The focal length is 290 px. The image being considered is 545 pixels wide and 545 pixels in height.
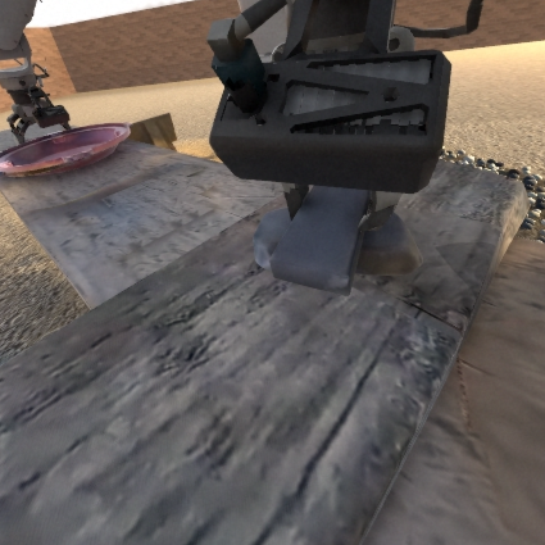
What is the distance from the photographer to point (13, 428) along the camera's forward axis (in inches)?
6.56

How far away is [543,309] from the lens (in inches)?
9.19

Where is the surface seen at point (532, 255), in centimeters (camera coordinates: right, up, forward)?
(23.2, 2.1, 27.4)

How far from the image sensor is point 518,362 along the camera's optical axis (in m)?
0.208

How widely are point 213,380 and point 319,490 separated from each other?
0.070 metres

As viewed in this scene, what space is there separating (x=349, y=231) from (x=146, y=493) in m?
0.170

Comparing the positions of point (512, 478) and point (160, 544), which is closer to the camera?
point (160, 544)

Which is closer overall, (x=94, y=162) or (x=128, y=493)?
(x=128, y=493)

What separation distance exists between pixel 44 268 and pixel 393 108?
2024 mm

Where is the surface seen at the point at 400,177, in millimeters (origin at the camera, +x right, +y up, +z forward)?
(35, 28, 79)

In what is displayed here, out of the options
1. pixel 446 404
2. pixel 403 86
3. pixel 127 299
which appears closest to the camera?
pixel 403 86

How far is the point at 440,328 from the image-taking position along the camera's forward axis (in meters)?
0.194

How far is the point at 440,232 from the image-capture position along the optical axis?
0.258 meters

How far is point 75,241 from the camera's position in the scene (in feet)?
1.200

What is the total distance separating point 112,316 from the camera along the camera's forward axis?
0.706ft

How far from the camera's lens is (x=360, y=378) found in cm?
17.6

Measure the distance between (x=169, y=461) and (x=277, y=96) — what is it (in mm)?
164
